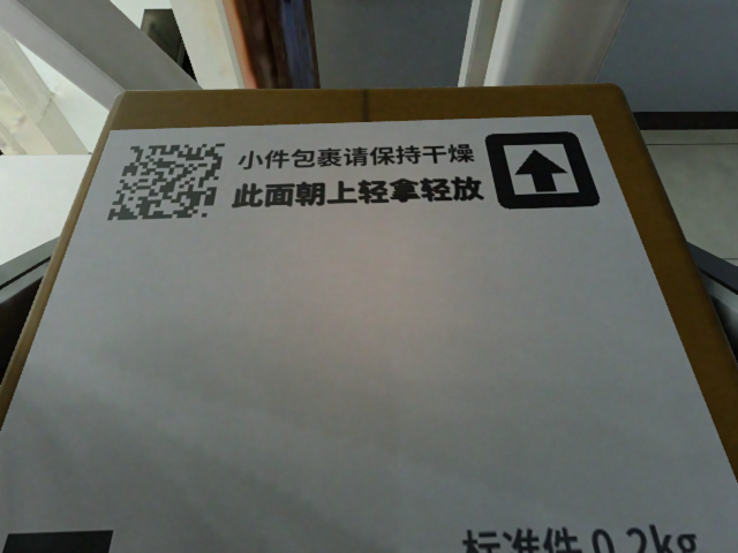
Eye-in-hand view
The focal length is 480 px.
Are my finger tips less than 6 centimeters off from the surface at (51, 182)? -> Nope
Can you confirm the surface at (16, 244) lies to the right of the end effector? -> Nope
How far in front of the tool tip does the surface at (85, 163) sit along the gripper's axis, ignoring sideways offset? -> 7.1 centimeters
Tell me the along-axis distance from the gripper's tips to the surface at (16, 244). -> 4.6 centimeters
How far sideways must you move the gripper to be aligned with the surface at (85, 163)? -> Left 8.7 centimeters
